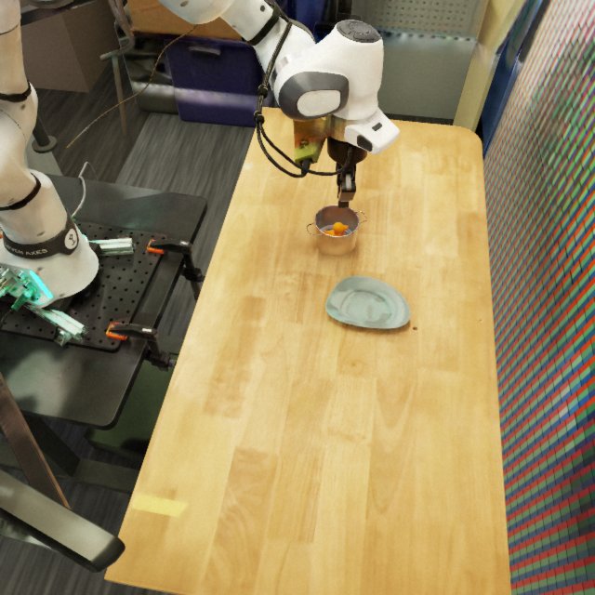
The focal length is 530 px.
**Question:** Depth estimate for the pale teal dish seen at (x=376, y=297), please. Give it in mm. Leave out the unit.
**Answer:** 1084

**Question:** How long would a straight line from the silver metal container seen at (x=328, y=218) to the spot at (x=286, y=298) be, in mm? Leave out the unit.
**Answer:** 222

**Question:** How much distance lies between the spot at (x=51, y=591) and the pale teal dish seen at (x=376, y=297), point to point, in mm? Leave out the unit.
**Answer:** 1196

